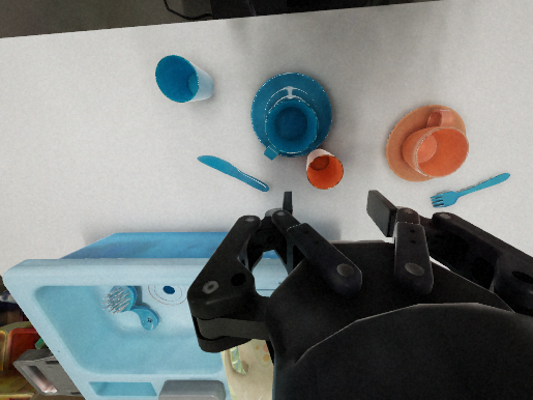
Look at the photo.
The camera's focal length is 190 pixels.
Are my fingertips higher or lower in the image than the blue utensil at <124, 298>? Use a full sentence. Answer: In the image, the fingertips appear higher than the blue utensil at <124, 298>.
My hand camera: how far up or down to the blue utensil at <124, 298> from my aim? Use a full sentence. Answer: The up/down move of the end effector in its own frame that lines it up with the blue utensil at <124, 298> is 18.0 cm down.
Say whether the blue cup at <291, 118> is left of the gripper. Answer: Yes.
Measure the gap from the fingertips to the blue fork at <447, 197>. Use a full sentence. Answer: The distance from the fingertips to the blue fork is 21.5 cm.
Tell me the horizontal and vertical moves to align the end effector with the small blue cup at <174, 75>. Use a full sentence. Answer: Lining up the fingers on the small blue cup at <174, 75> means moving them 15.8 cm left and 10.9 cm up.
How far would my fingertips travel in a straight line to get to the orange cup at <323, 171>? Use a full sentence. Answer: The orange cup at <323, 171> sits 9.3 cm from the gripper's fingertips.
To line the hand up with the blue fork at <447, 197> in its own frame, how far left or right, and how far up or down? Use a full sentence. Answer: To line the gripper up with the blue fork at <447, 197> in its own frame, it should move 18.7 cm right and 4.2 cm down.
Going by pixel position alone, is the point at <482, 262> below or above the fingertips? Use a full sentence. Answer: In the photo, the point at <482, 262> is below the fingertips.
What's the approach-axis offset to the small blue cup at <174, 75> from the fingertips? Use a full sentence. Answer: The forward offset of the small blue cup at <174, 75> from the gripper's fingertips along the gripper's axis is 6.8 cm.
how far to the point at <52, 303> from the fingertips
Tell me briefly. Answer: Distance from the fingertips to the point at <52, 303>: 35.5 cm.
